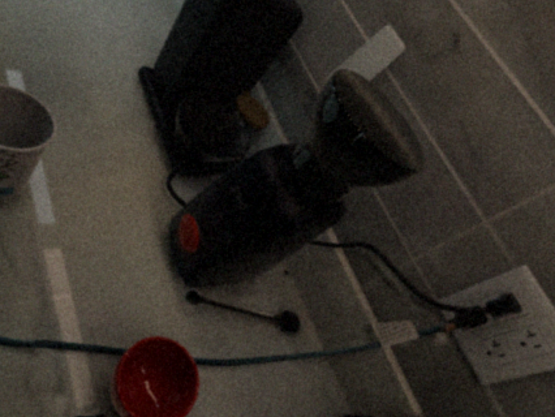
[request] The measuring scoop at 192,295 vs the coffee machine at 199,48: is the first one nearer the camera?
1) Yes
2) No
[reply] 1) Yes
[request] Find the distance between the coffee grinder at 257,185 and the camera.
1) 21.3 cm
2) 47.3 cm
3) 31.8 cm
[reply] 2) 47.3 cm
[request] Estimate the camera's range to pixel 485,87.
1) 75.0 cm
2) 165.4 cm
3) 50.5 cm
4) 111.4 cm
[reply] 3) 50.5 cm
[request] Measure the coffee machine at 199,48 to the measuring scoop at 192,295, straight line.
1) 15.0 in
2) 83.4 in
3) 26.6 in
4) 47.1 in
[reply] 1) 15.0 in
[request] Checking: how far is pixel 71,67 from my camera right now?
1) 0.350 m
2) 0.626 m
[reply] 2) 0.626 m
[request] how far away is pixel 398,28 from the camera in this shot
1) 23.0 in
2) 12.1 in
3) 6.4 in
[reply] 1) 23.0 in
